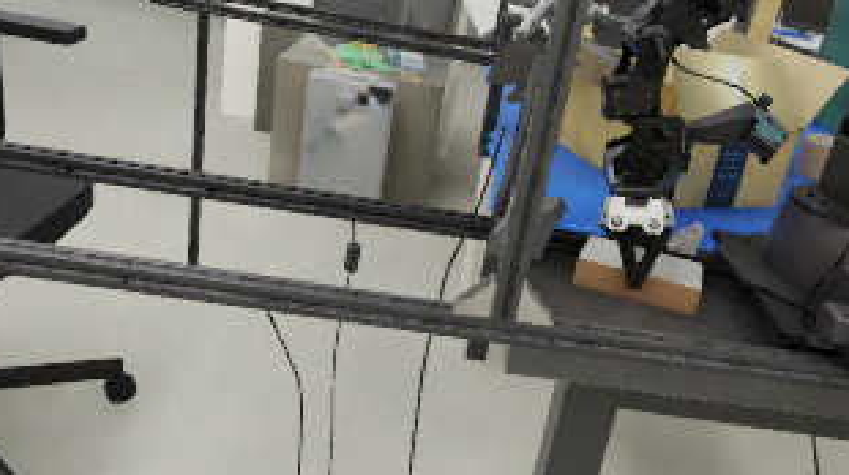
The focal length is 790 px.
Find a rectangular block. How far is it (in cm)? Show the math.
Position in the image: (593, 263)
Opposite edges: (579, 259), (701, 290)
Apparent span = √((701 − 579)² + (290 − 259)²) = 126 px
Actual span ≈ 11.2 cm
Distance from the camera = focal length × actual span ÷ apparent span = 790 × 11.2 ÷ 126 = 70.2 cm
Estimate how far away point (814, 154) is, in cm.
122.3
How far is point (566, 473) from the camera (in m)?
0.726
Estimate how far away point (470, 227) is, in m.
0.783
